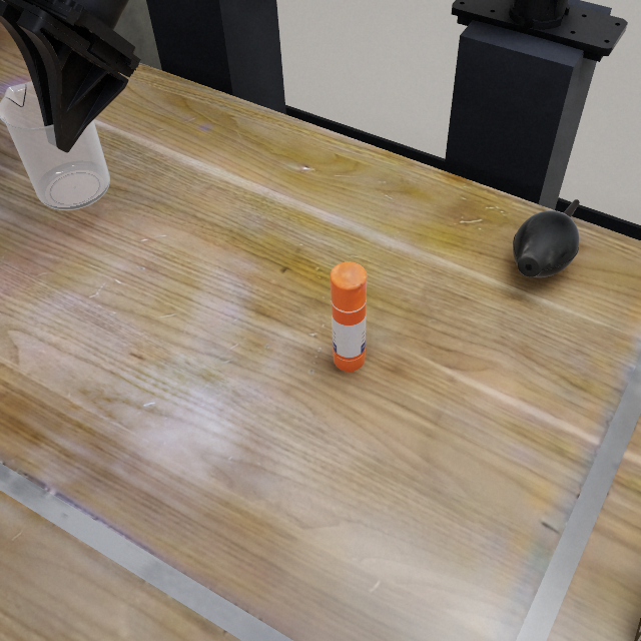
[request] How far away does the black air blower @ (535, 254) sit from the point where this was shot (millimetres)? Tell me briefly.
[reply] Depth: 624 mm.
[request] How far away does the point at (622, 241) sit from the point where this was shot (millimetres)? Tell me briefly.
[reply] Depth: 695 mm.
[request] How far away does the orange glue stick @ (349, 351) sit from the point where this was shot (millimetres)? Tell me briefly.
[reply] Depth: 594 mm.
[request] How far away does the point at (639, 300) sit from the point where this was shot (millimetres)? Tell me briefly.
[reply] Depth: 652 mm.
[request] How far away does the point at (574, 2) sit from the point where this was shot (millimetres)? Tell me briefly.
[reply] Depth: 949 mm.
